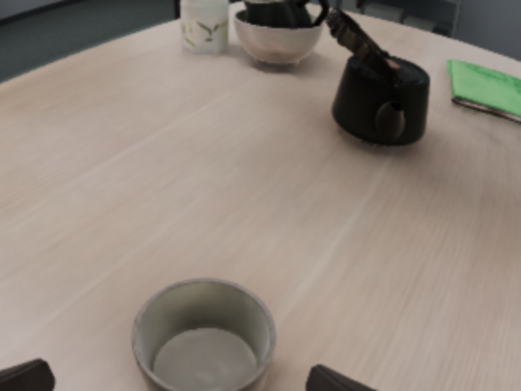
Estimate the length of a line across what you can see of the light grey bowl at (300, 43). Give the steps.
Physical size ≈ 9.7 cm
Edges: (236, 34), (315, 47)
Size in pixels = sqrt((315 - 236)^2 + (47 - 34)^2) = 80 px
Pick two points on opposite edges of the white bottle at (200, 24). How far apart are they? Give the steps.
Physical size ≈ 6.5 cm
Edges: (180, 24), (228, 24)
Size in pixels = 228 - 180 = 48 px
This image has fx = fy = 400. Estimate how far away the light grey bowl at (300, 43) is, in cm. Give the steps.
Distance = focal length * physical size / size in pixels = 400 * 9.7 / 80 = 48.5 cm
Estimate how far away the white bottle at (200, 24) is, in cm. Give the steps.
Distance = focal length * physical size / size in pixels = 400 * 6.5 / 48 = 54.2 cm
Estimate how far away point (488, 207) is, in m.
0.26
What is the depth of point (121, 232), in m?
0.25
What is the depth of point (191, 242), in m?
0.24
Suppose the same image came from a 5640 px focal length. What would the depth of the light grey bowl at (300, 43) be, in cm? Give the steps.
Distance = focal length * physical size / size in pixels = 5640 * 9.7 / 80 = 683.8 cm
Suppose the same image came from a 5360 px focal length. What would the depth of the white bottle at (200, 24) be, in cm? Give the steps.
Distance = focal length * physical size / size in pixels = 5360 * 6.5 / 48 = 725.8 cm
